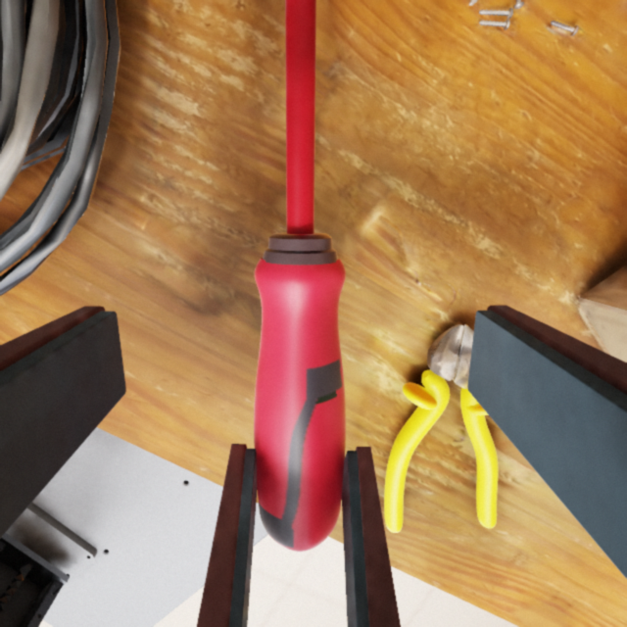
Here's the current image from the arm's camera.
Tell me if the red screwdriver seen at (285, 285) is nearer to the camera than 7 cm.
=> no
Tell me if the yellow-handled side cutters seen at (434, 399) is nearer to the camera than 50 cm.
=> yes
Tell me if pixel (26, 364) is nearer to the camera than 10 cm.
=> yes
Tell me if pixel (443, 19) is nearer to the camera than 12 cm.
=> no
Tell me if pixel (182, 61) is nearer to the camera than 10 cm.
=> no
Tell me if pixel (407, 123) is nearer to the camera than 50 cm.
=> yes
